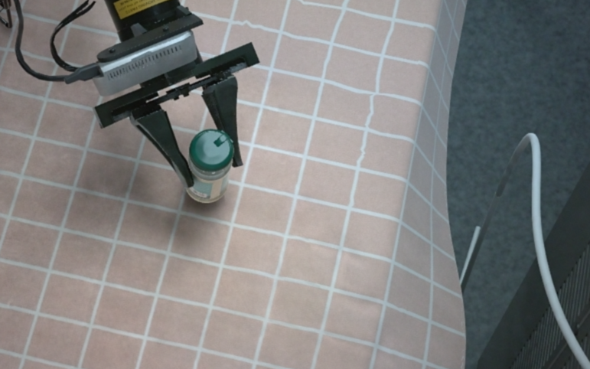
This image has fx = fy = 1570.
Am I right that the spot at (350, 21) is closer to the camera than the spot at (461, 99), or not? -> Yep
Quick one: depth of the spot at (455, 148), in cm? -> 224 cm
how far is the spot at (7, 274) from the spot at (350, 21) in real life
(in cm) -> 39 cm
